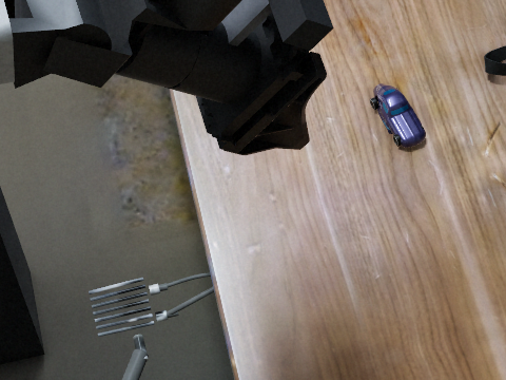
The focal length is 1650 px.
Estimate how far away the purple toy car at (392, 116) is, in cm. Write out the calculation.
Real size ≈ 2.9 cm
Edges: (383, 123), (410, 106)
Apparent size = √((410 - 383)² + (123 - 106)²) = 32 px
Depth = focal length · real size / apparent size = 1650 · 2.9 / 32 = 149.5 cm
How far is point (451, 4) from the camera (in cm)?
157.3
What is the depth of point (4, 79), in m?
1.068
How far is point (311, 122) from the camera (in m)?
1.508
